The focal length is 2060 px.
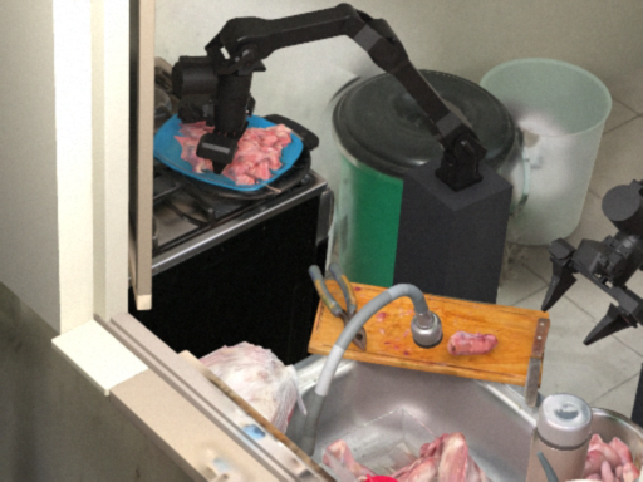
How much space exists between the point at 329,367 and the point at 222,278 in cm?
72.0

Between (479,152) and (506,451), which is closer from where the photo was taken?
(506,451)

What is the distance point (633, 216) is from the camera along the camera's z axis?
9.535 ft

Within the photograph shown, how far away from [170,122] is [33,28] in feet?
2.97

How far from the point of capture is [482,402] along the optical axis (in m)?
3.31

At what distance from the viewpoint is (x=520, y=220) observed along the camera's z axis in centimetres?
491.7

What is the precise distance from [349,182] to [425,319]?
61.58 inches

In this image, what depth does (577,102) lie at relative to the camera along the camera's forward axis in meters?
4.98

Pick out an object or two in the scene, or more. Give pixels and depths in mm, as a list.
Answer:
- tap (430,326): 3055 mm
- oven (320,249): 3762 mm
- pliers (344,286): 3418 mm
- blue plate (165,134): 3656 mm

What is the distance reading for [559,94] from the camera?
16.391 feet

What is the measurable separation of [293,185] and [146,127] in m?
0.70

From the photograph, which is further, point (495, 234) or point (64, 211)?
point (495, 234)

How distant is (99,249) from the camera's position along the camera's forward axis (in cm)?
301.5

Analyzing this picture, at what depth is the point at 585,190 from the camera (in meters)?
4.94

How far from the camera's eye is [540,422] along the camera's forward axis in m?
2.88

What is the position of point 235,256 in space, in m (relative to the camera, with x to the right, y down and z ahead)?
(-0.150, 0.027, 3.589)

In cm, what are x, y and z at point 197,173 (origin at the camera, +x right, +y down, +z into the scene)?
(-21.4, -11.6, 357.4)

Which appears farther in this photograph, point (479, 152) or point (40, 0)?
point (479, 152)
